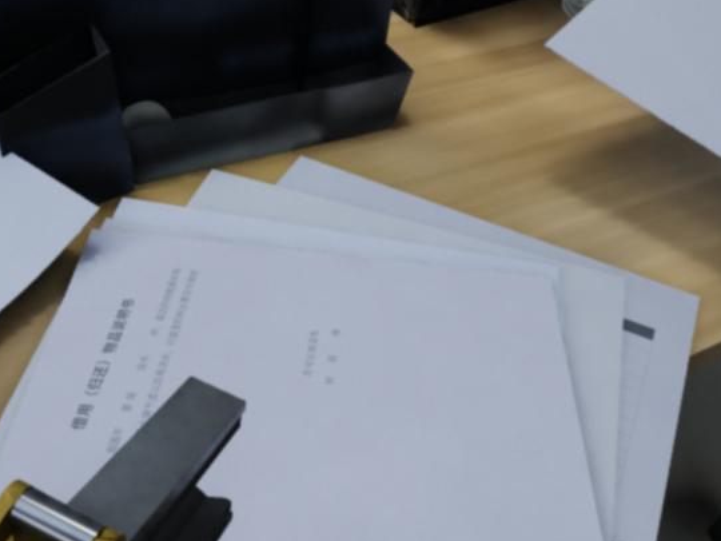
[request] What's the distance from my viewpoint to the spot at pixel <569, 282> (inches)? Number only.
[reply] 21.3
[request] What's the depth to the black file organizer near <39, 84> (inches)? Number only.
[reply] 20.5
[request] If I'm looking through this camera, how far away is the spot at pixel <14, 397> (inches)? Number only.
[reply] 16.4
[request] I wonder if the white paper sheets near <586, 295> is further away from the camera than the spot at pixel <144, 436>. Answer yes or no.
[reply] Yes
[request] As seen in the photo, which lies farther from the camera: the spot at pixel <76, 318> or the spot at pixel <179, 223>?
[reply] spot at pixel <179, 223>
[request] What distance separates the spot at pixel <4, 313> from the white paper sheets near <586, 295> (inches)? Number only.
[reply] 14.3
